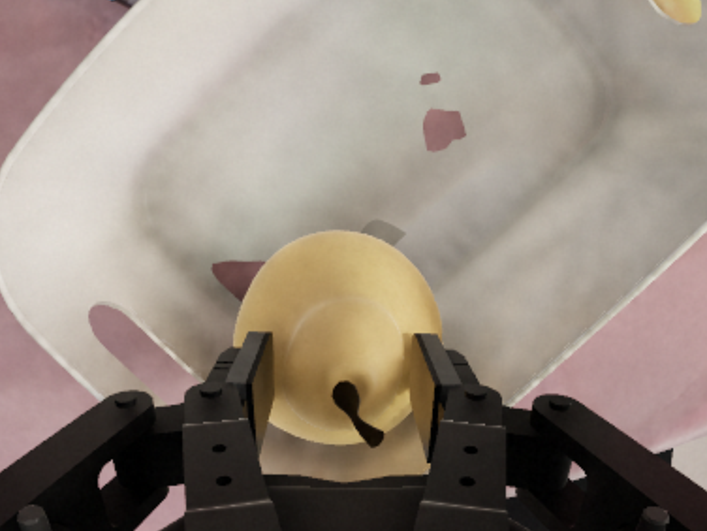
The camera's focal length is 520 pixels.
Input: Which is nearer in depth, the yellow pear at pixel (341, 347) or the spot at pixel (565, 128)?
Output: The yellow pear at pixel (341, 347)
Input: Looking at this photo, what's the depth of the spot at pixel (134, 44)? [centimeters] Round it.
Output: About 14 cm
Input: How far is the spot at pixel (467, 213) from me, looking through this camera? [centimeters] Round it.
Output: About 25 cm
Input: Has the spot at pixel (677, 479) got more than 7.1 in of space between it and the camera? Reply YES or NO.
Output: NO
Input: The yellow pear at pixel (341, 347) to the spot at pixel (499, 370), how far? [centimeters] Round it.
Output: About 7 cm
